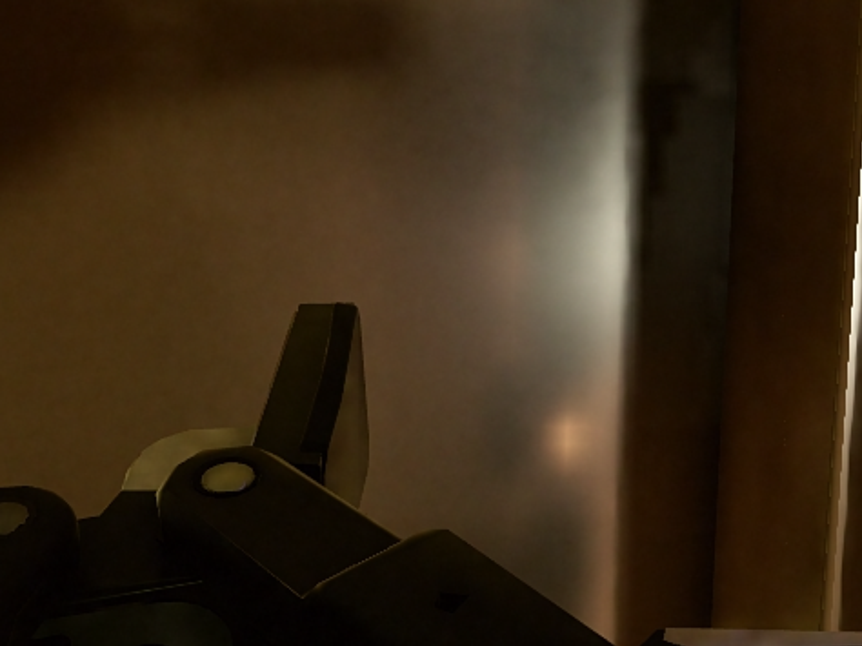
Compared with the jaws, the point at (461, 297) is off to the left.
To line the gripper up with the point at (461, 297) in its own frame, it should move 0.033 m to the left and 0.082 m down.
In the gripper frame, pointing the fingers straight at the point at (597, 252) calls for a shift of 0.007 m to the right and 0.070 m down.
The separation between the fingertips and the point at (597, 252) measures 0.212 m.
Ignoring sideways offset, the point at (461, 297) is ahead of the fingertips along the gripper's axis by 0.194 m.
